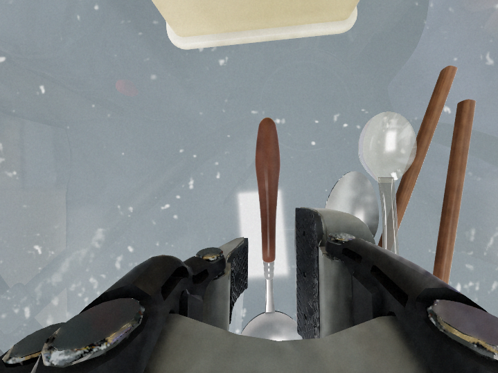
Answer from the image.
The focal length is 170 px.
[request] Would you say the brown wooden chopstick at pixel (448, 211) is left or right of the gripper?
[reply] Going by the photo, right.
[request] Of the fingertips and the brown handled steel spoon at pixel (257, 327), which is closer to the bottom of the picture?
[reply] The brown handled steel spoon at pixel (257, 327) is nearer the bottom of the picture than the fingertips.
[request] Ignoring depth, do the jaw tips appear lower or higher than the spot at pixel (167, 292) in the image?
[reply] In the image, the jaw tips appear higher than the spot at pixel (167, 292).
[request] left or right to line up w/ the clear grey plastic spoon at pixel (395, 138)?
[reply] My answer: right.
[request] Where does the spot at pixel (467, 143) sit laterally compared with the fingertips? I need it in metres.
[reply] Probably 0.132 metres right.
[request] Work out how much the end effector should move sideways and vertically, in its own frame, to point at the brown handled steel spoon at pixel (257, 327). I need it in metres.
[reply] It's 0.009 metres left and 0.053 metres down.
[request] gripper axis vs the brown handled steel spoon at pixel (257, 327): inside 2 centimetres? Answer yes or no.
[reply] No.
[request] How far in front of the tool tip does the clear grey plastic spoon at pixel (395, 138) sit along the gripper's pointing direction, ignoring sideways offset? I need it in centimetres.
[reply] 0.7 centimetres in the pointing direction.
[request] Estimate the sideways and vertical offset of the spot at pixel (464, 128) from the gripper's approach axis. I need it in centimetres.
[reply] It's 13.1 centimetres right and 7.7 centimetres up.
